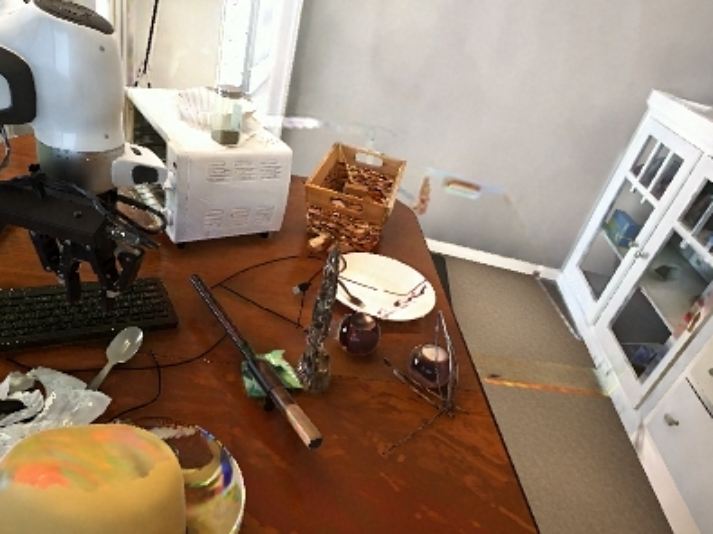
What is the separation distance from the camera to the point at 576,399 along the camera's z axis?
7.000ft

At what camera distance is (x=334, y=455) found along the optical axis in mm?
695

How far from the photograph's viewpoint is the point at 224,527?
1.750ft

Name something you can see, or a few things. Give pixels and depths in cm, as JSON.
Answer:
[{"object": "metal spoon", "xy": [125, 341], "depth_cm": 76.8}, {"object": "crumpled white cloth", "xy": [82, 403], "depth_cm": 64.5}, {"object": "dark rod", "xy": [298, 417], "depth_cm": 65.0}, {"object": "white plate", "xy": [405, 291], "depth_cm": 106.3}]

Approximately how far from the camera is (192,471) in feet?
1.987

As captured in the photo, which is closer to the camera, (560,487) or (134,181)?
(134,181)

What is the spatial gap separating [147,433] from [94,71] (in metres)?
0.359

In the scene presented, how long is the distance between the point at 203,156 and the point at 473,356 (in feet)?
5.261

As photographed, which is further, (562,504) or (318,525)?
(562,504)

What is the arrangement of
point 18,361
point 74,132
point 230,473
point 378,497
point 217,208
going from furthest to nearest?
point 217,208
point 18,361
point 378,497
point 230,473
point 74,132

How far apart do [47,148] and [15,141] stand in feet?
2.817

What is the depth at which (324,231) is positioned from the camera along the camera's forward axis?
1.164 m

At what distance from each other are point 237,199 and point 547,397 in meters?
1.614

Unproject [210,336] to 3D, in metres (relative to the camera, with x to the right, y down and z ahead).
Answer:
(-0.233, 0.111, 0.831)

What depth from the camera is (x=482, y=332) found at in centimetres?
237.8

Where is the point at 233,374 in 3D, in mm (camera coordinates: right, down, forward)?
(-182, 159, 775)

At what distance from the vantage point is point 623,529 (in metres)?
1.648

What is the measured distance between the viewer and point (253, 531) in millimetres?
583
